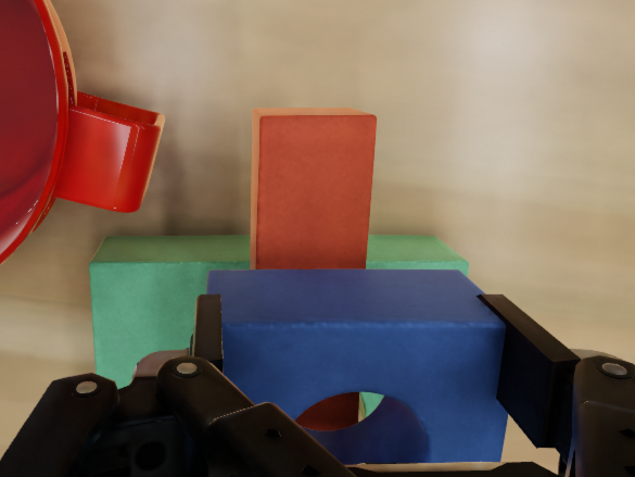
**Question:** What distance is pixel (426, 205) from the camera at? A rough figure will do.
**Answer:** 28 cm or so.

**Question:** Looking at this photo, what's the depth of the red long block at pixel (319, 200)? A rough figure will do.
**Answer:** It's about 19 cm away.

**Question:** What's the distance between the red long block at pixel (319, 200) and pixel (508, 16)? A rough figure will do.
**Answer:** 13 cm or so.

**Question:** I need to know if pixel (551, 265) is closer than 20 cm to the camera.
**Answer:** No

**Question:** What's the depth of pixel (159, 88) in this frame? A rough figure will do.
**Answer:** The camera is 24 cm from pixel (159, 88).

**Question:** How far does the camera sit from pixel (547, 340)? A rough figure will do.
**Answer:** Looks like 14 cm.

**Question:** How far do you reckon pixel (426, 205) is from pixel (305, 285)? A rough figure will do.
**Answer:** The distance is about 13 cm.

